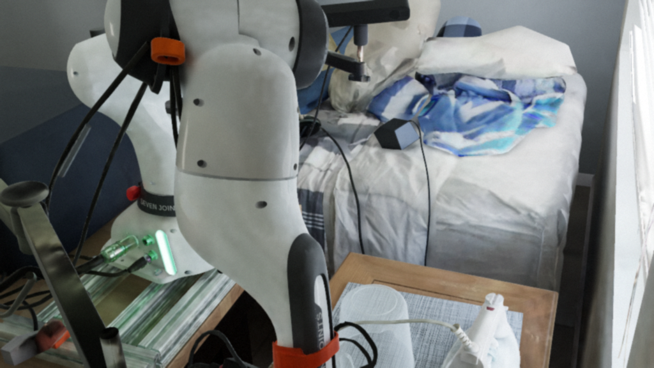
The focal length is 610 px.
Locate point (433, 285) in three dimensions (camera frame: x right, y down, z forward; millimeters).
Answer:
(206, 196, 1184)

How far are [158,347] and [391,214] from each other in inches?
29.66

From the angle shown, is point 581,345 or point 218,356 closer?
point 218,356

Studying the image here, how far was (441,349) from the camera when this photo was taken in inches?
40.29

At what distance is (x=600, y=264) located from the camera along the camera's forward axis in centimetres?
139.4

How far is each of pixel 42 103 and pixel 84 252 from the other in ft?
0.938

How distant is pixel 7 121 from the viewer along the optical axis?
1.045m

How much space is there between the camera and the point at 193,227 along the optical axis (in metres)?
0.522

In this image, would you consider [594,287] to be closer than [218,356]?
No

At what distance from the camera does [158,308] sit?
0.976 m

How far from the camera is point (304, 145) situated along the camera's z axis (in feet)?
5.622

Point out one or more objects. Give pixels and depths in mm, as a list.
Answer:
- blue patterned towel (479, 137): 1719 mm
- white iron power cord (436, 322): 833 mm
- white clothes iron (489, 324): 885 mm
- small box (388, 135): 1672 mm

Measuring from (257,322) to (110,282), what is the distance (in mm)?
1064

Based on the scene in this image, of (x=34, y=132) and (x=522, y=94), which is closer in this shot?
(x=34, y=132)

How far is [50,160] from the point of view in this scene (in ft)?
3.488

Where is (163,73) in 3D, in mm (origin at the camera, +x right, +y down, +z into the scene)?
(-144, -97, 537)

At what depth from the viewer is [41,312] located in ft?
3.068

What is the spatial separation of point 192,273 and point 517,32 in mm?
1259
